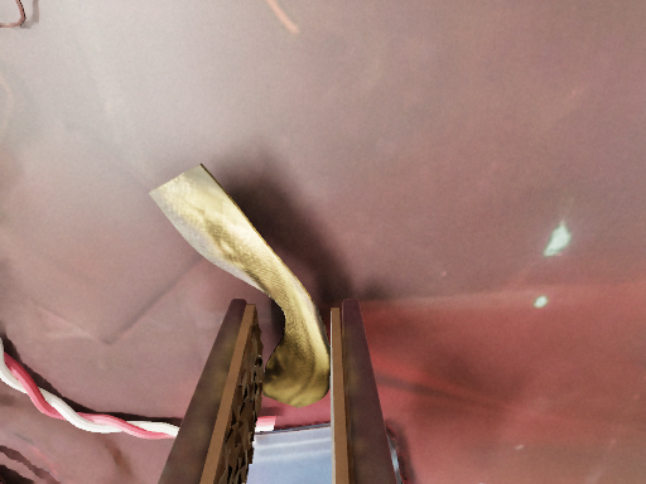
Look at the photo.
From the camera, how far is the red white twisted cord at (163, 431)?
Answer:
13.4 cm.
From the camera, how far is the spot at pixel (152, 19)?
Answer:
7.4 cm.
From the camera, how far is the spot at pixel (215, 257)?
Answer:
8.2 cm.
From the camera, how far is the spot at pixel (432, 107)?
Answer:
8.2 cm.
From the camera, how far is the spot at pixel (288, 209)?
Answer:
9.5 cm.
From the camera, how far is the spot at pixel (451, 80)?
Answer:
7.9 cm.
